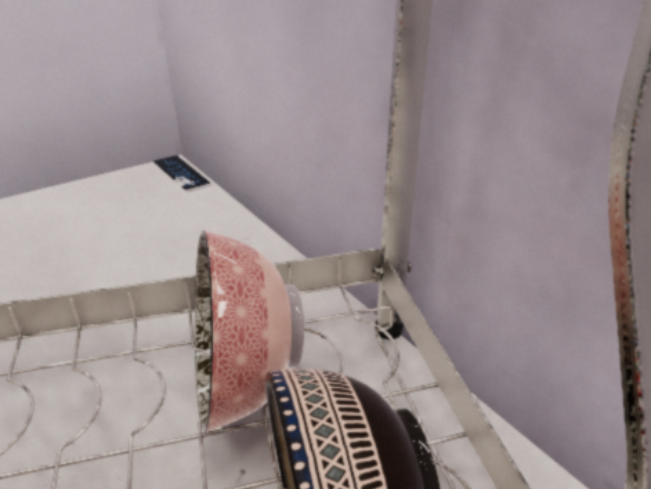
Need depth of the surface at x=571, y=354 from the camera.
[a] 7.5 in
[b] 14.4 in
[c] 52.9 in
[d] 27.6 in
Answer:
b
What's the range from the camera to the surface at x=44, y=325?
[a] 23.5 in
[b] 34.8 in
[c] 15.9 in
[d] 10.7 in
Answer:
c
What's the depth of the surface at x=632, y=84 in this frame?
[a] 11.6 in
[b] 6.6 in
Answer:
b
